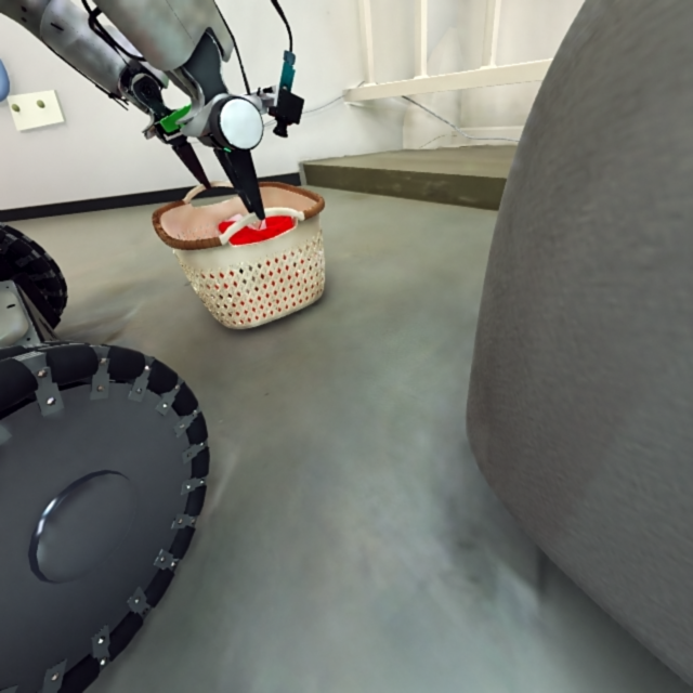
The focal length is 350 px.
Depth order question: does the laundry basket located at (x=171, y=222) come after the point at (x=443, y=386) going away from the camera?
Yes
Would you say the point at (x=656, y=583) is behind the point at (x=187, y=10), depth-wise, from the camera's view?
No
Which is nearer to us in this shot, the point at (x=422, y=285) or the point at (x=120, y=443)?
The point at (x=120, y=443)
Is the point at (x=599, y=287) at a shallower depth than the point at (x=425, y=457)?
Yes
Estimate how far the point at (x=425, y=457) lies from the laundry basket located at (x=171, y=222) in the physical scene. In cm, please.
57.6 cm
